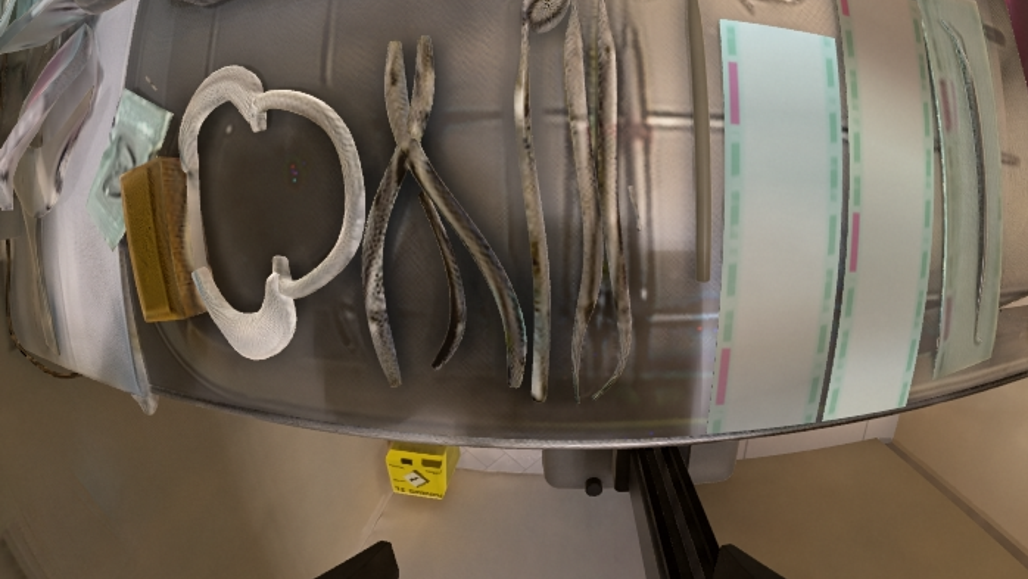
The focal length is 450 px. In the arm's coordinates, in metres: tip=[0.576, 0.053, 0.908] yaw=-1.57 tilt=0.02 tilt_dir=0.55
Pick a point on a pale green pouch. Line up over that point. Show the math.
Pale green pouch: at (971, 74)
Where the gripper would land: (568, 238)
Offset right in the picture ≈ 0.187 m
Offset up in the picture ≈ 0.163 m
Picture right, in the arm's axes = (cos(yaw), sin(yaw)) = (cos(-1.57), sin(-1.57)) = (0.001, -1.000)
Picture up, in the arm's axes = (-sin(yaw), cos(yaw)) = (1.000, 0.001)
Move = offset right × picture right + offset up × picture up = 0.187 × (0.001, -1.000) + 0.163 × (1.000, 0.001) = (0.163, -0.187) m
Target = tip + move = (0.576, 0.053) + (0.163, -0.187) = (0.739, -0.134) m
Distance to move = √(0.163² + (-0.187)²) = 0.248 m
Lined up before moving (within 0.02 m)? 0.248 ≥ 0.02, so no
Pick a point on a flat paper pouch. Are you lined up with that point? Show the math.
Flat paper pouch: at (884, 84)
Where the gripper would land: (568, 238)
Offset right in the picture ≈ 0.130 m
Offset up in the picture ≈ 0.148 m
Picture right, in the arm's axes = (cos(yaw), sin(yaw)) = (cos(-1.57), sin(-1.57)) = (0.001, -1.000)
Picture up, in the arm's axes = (-sin(yaw), cos(yaw)) = (1.000, 0.001)
Move = offset right × picture right + offset up × picture up = 0.130 × (0.001, -1.000) + 0.148 × (1.000, 0.001) = (0.148, -0.130) m
Target = tip + move = (0.576, 0.053) + (0.148, -0.130) = (0.724, -0.077) m
Distance to move = √(0.148² + (-0.130)²) = 0.197 m
Lined up (within 0.02 m)? 0.197 ≥ 0.02, so no
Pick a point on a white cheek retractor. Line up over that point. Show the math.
White cheek retractor: at (249, 332)
Where the gripper would land: (568, 238)
Offset right in the picture ≈ -0.123 m
Offset up in the picture ≈ 0.047 m, after correcting for the viewing angle (in raw pixels, the point is below the landing spot)
Picture right, in the arm's axes = (cos(yaw), sin(yaw)) = (cos(-1.57), sin(-1.57)) = (0.001, -1.000)
Picture up, in the arm's axes = (-sin(yaw), cos(yaw)) = (1.000, 0.001)
Move = offset right × picture right + offset up × picture up = -0.123 × (0.001, -1.000) + 0.047 × (1.000, 0.001) = (0.047, 0.123) m
Target = tip + move = (0.576, 0.053) + (0.047, 0.123) = (0.623, 0.176) m
Distance to move = √(0.047² + 0.123²) = 0.132 m
Lined up before moving (within 0.02 m)? 0.132 ≥ 0.02, so no
